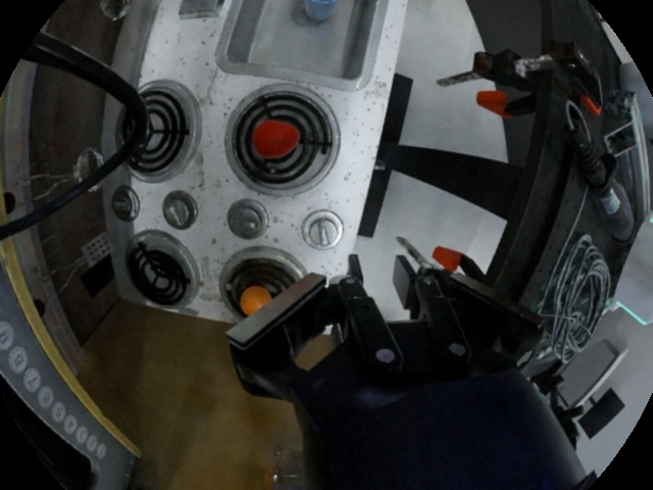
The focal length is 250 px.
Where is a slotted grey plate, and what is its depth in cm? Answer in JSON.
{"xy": [95, 261], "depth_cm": 20.2}
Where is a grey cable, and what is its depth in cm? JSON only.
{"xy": [582, 338], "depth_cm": 17.1}
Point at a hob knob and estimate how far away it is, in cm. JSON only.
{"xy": [318, 231], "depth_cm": 30.0}
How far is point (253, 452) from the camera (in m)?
0.186
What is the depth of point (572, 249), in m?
0.175
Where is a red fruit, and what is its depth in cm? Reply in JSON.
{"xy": [286, 138], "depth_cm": 21.5}
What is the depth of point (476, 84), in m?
0.716
